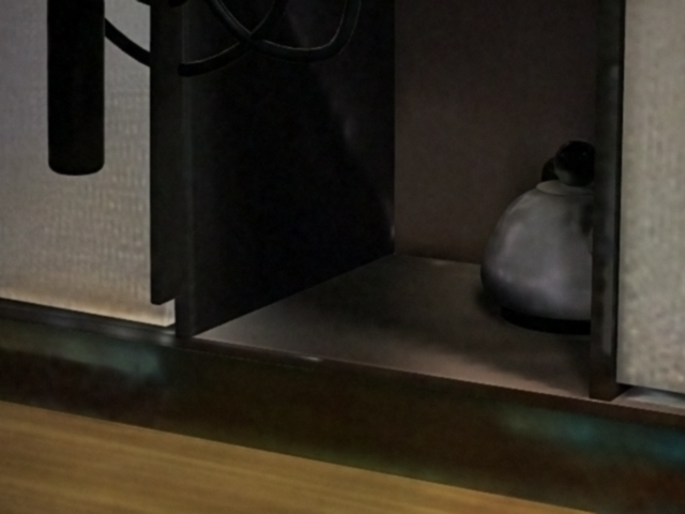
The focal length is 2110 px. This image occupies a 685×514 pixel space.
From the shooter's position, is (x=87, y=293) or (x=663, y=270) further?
(x=87, y=293)

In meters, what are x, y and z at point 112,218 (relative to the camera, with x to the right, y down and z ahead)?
(-0.152, -0.025, 1.396)

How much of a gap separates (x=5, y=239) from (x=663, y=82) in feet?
1.612

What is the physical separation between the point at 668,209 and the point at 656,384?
107mm

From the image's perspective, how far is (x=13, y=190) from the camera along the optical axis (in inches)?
56.62

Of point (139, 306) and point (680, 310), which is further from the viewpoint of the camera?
point (139, 306)

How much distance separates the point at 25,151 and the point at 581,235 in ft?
1.241

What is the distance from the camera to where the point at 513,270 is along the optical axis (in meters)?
1.389

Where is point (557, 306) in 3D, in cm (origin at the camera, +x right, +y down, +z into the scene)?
(14.0, 3.2, 137.6)

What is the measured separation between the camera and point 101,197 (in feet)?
4.586

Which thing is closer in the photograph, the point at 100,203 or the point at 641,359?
the point at 641,359

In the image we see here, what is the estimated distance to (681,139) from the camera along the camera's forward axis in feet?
3.950

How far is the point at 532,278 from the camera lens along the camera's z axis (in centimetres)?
137.9

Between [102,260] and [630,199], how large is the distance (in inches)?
14.83

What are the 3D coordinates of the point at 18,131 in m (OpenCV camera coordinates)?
(-0.219, -0.085, 1.425)

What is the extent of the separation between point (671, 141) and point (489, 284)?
0.238m

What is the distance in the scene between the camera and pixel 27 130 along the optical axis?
55.92 inches

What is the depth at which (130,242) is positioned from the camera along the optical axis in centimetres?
139.3

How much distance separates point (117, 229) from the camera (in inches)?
54.97

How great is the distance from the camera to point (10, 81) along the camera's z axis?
1420mm

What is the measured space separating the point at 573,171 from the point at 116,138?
30.3cm
